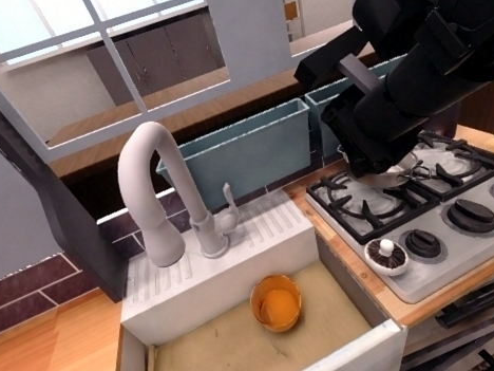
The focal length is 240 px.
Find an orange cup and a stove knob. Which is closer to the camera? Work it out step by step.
Orange cup: pixel (268, 295), depth ≈ 40.8 cm
Stove knob: pixel (432, 248), depth ≈ 28.4 cm
Comparison: 28.4 < 40.8
Closer: stove knob
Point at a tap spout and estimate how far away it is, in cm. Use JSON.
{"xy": [165, 246], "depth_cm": 21.8}
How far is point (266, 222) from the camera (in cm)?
42.0
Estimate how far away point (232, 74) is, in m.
0.356
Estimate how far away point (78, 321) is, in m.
0.362
